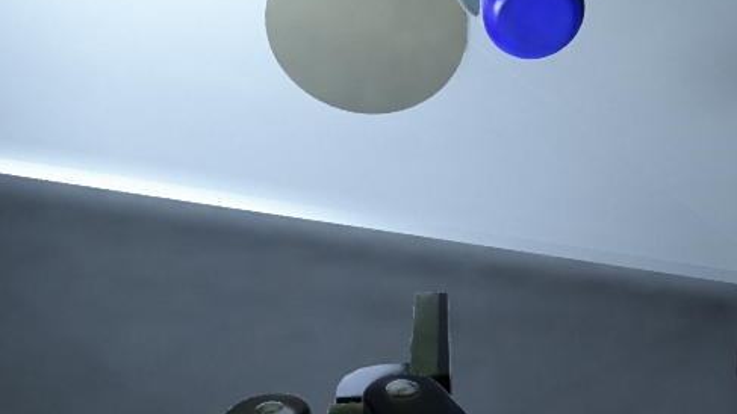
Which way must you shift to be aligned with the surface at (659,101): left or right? right
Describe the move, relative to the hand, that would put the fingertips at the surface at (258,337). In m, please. 0.14 to the left / 0.14 down / 0.28 forward
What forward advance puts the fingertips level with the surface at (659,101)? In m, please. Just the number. 0.33
